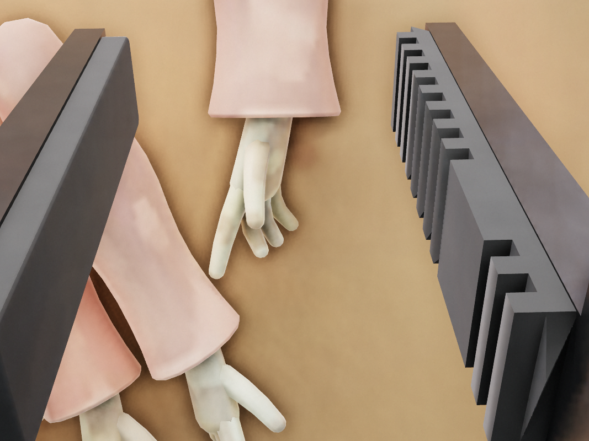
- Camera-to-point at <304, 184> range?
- Estimated at 140 mm.
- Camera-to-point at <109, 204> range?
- Estimated at 80 mm.
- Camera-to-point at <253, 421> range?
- Estimated at 148 mm.
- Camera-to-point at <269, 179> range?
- Estimated at 128 mm.
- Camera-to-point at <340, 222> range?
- Estimated at 141 mm.
